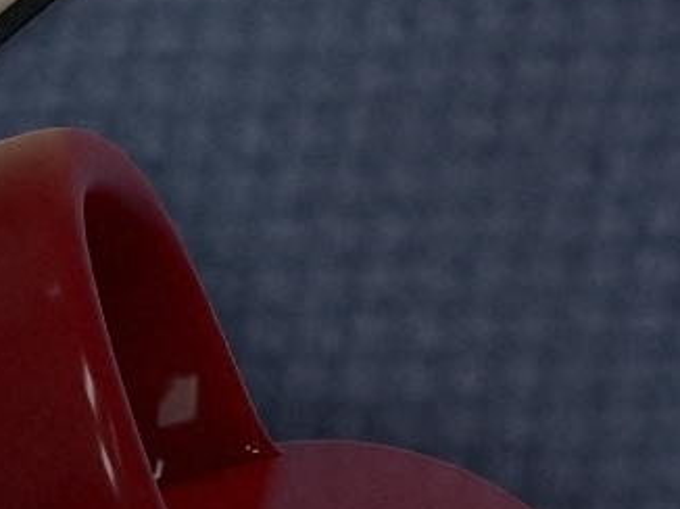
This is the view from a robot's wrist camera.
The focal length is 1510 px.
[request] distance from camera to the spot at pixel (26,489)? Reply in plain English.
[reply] Roughly 71 millimetres from the viewpoint.
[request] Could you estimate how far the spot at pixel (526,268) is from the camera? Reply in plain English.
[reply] Maybe 155 millimetres.
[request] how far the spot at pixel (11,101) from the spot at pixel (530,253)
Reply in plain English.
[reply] Estimated: 55 millimetres.
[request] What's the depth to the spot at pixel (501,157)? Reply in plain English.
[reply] Roughly 154 millimetres from the viewpoint.
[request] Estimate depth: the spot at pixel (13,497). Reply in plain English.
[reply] The depth is 71 millimetres.
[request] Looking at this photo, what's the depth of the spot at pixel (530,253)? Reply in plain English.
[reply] The camera is 155 millimetres from the spot at pixel (530,253).
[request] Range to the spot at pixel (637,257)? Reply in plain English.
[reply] 155 millimetres, roughly.
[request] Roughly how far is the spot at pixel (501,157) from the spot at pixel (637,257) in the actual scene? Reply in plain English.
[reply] Close to 17 millimetres.
